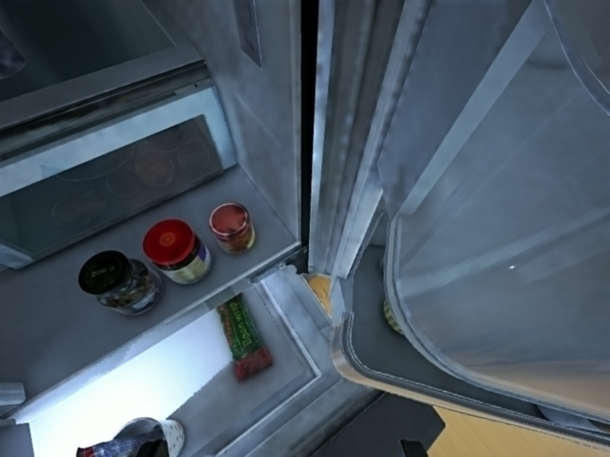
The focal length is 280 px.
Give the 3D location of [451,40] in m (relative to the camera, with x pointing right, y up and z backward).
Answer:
(0.040, 0.052, -0.078)

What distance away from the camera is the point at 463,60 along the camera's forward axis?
0.241ft

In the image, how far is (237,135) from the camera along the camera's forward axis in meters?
0.437

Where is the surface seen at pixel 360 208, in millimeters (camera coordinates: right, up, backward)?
(37, 13, -187)

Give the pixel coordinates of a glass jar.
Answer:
[114, 268]

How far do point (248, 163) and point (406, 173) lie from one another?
1.293 feet

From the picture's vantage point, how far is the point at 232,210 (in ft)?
1.387

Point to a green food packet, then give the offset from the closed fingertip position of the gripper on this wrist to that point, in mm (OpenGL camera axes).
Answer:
(245,351), offset (-109, -169, -449)

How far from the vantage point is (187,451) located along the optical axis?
48.9cm

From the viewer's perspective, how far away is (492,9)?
0.063 metres

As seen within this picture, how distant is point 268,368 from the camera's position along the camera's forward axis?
1.817 ft

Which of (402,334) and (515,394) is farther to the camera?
(402,334)

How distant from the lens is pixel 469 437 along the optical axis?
3.453 feet

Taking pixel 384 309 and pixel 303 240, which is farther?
pixel 303 240

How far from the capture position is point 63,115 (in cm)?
33.1

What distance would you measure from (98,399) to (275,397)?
0.330 meters

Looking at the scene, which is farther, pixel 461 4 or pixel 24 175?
pixel 24 175

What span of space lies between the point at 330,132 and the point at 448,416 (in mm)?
1306

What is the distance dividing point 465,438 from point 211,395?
1.049m
